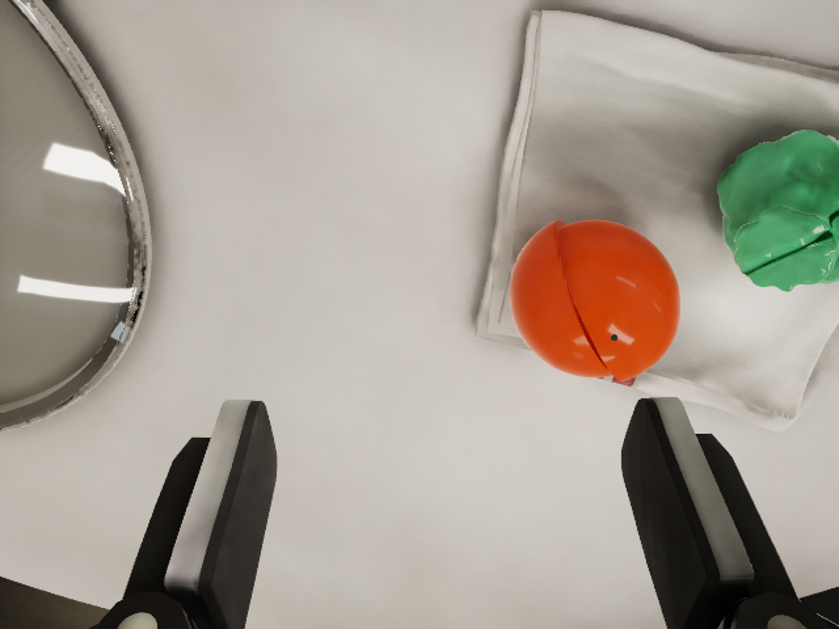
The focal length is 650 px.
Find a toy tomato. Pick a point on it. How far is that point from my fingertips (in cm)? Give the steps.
Where the fingertips would meet: at (447, 399), depth ≈ 13.1 cm
Toy tomato: at (568, 332), depth ≈ 21.7 cm
Ahead = object depth - fingertip depth = 21.7 - 13.1 = 8.6 cm
Right of the fingertips ≈ 4.4 cm
Down from the fingertips ≈ -1.1 cm
Distance = √(ahead² + right² + down²) = √(8.6² + 4.4² + (-1.1)²) = 9.7 cm
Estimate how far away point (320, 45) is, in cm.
22.7
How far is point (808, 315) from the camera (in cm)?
26.2
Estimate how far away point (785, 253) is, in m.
0.19
